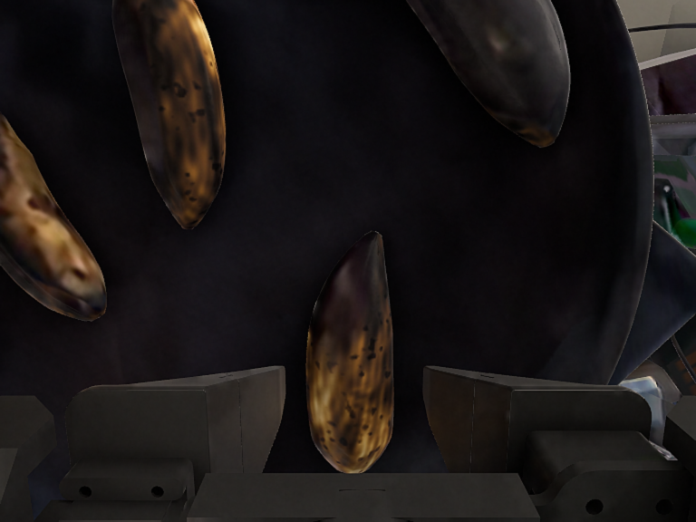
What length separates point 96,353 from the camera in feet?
0.653

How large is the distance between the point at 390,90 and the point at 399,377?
104 mm

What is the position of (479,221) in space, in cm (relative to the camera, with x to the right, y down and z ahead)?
(4.7, -1.4, 19.3)

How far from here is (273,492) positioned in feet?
0.257

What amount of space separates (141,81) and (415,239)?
0.336 ft

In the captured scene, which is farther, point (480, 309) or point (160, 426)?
point (480, 309)

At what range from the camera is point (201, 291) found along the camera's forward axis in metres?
0.195

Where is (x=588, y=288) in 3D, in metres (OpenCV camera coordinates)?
(0.085, 0.010, 0.191)

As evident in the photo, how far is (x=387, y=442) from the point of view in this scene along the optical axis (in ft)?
0.617

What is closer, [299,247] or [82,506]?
[82,506]

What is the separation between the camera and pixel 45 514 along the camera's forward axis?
0.102m

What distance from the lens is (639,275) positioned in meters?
0.182

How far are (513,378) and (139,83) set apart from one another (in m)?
0.133

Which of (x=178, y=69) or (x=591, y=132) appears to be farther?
(x=591, y=132)

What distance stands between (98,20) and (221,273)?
0.092 meters

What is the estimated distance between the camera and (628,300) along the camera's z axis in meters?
0.184

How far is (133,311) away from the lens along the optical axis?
7.72 inches
